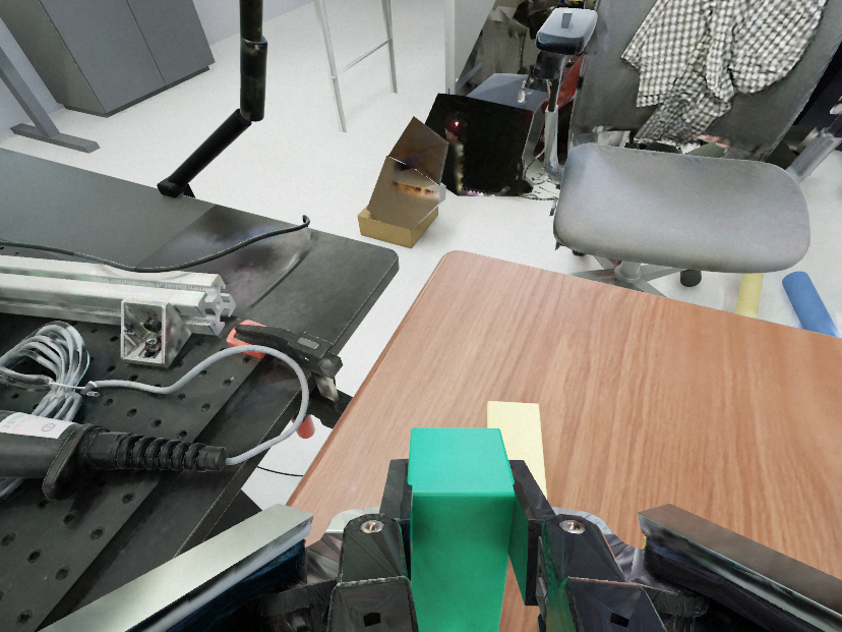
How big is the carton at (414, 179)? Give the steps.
Actual size: about 42.0 cm
Endpoints: (384, 242), (437, 134)
Apparent size = sqrt((437 - 384)^2 + (242 - 134)^2) = 120 px
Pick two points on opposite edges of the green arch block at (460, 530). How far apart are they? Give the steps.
Actual size: about 2.6 cm
Endpoints: (413, 530), (510, 530)
Apparent size = 510 - 413 = 97 px
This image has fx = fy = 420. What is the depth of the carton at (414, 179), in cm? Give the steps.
Depth = focal length * actual size / apparent size = 420 * 42.0 / 120 = 147.0 cm
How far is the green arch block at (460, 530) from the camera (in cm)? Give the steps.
Depth = focal length * actual size / apparent size = 420 * 2.6 / 97 = 11.3 cm
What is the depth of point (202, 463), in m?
0.280
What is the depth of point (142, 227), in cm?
49.6
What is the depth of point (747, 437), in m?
0.267
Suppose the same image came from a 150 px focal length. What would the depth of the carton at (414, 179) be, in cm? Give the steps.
Depth = focal length * actual size / apparent size = 150 * 42.0 / 120 = 52.5 cm
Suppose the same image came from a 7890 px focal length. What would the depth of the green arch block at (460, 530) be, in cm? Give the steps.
Depth = focal length * actual size / apparent size = 7890 * 2.6 / 97 = 211.5 cm
